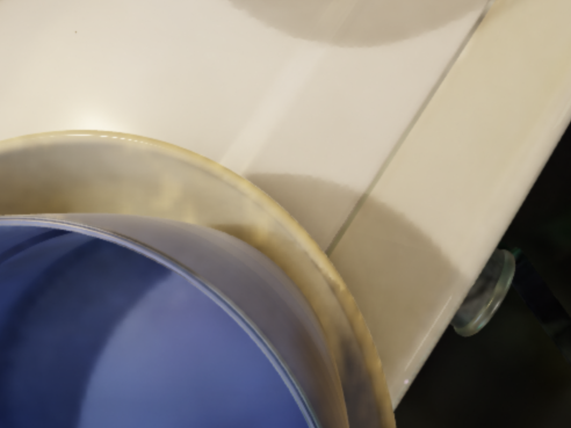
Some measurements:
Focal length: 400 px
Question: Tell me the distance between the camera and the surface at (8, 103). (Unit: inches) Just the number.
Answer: 6.2

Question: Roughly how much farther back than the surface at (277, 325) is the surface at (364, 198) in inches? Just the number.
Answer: 2.5

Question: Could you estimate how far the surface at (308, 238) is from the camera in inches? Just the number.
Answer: 3.4

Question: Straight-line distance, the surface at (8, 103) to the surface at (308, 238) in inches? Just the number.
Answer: 5.2

